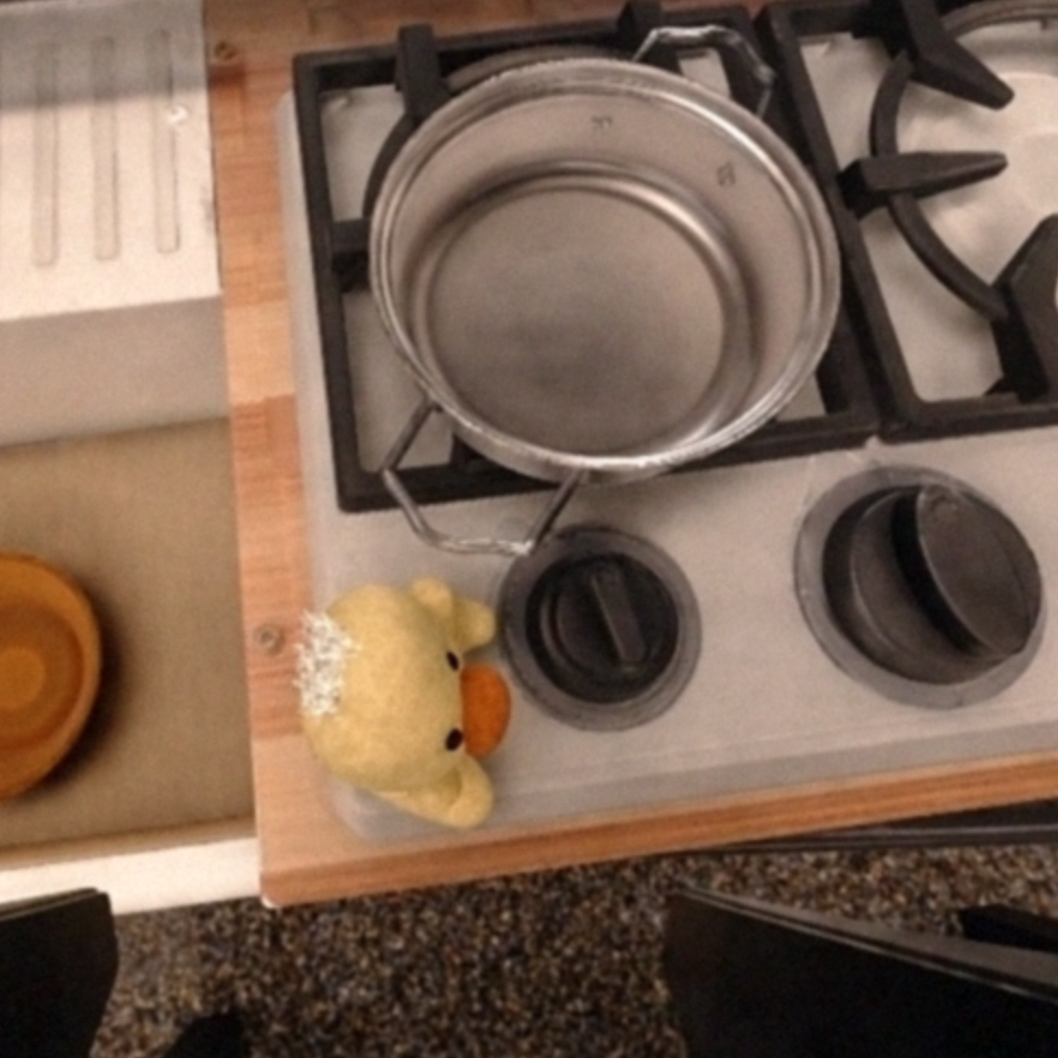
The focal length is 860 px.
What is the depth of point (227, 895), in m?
0.21
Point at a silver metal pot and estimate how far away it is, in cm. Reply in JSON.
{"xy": [590, 269], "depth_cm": 21.3}
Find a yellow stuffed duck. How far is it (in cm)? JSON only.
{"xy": [400, 736], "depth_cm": 14.1}
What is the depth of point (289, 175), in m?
0.25
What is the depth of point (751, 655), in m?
0.20
